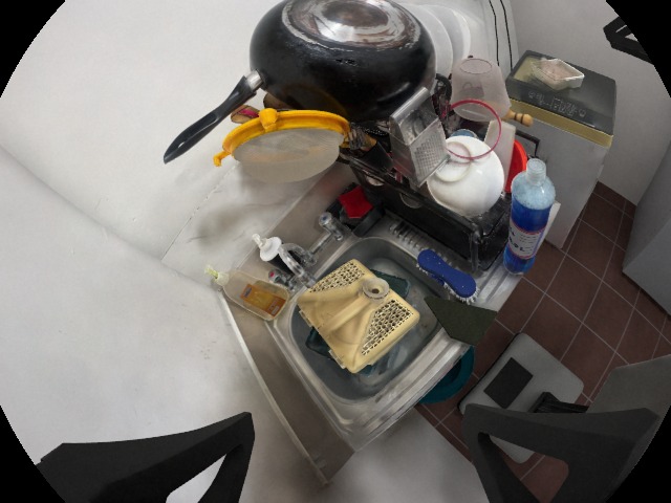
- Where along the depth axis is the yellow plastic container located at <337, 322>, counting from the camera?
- 21.9 inches
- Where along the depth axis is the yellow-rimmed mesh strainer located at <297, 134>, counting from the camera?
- 10.6 inches
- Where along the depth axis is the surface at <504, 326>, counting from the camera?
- 43.7 inches
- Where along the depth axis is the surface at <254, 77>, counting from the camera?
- 10.6 inches
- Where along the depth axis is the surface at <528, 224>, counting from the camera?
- 12.5 inches
